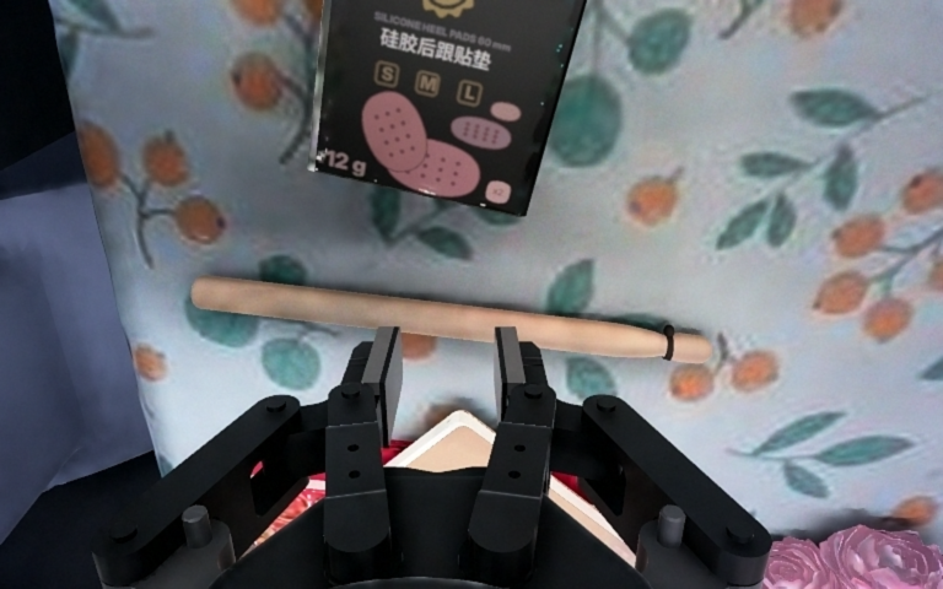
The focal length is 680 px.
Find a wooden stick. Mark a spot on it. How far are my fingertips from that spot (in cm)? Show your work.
Where the fingertips would meet: at (447, 361), depth ≈ 21.7 cm
Wooden stick: at (421, 324), depth ≈ 29.9 cm
Forward = object depth - fingertip depth = 29.9 - 21.7 = 8.2 cm
Right of the fingertips ≈ -1.4 cm
Down from the fingertips ≈ -0.8 cm
Straight-line distance = √(forward² + right² + down²) = √(8.2² + (-1.4)² + (-0.8)²) = 8.4 cm
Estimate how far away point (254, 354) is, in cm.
33.3
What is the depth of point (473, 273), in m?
0.30
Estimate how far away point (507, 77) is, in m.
0.21
